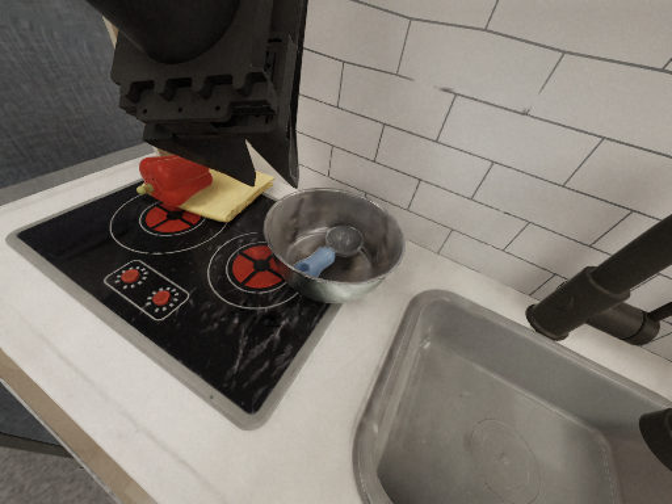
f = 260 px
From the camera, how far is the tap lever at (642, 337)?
About 19.7 cm
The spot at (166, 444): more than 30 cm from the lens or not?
No
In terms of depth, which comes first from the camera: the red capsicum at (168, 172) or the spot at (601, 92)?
The spot at (601, 92)
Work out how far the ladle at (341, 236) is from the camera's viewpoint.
About 26.6 cm
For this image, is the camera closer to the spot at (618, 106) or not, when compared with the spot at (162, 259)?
Yes
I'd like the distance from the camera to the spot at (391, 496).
About 19.3 cm
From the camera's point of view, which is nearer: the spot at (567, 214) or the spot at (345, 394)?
The spot at (345, 394)
